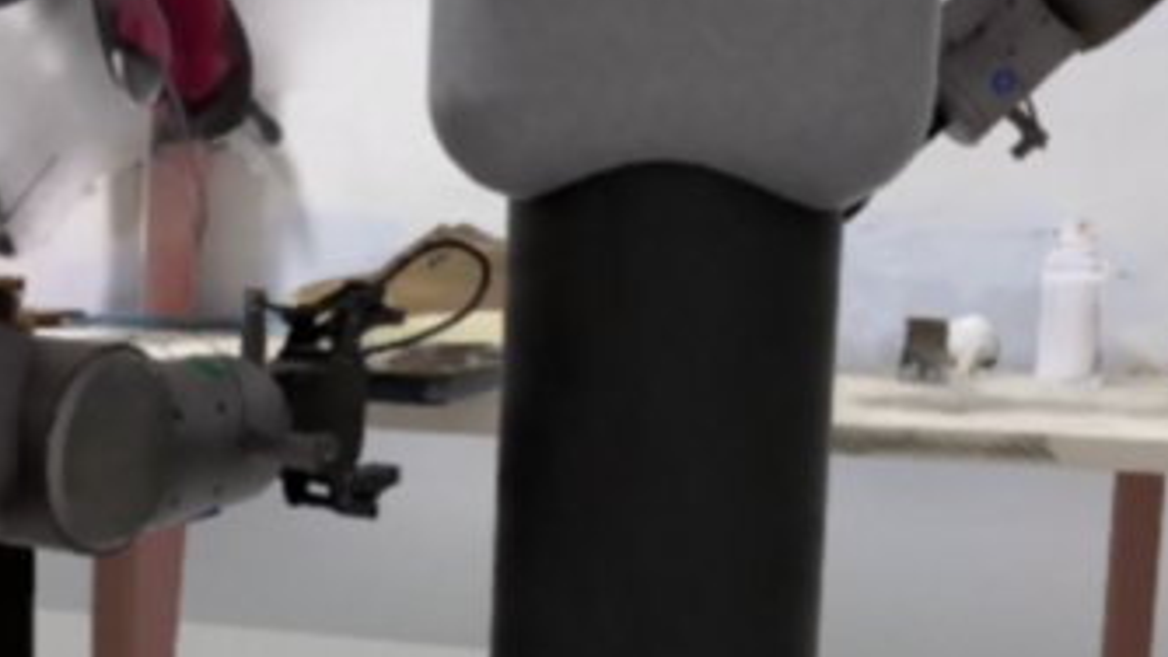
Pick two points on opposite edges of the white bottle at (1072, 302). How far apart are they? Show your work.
True span ~ 10.4 cm
Opposite edges: (1067, 387), (1076, 251)
Span in pixels = sqrt((1076 - 1067)**2 + (387 - 251)**2) = 136 px
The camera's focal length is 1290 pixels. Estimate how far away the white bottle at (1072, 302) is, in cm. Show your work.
Depth = focal length * true span / span in pixels = 1290 * 10.4 / 136 = 98.6 cm
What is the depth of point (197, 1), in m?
1.159
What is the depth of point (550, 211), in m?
0.464
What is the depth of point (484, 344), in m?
1.083
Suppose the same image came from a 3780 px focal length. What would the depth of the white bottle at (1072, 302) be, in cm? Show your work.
Depth = focal length * true span / span in pixels = 3780 * 10.4 / 136 = 289.1 cm
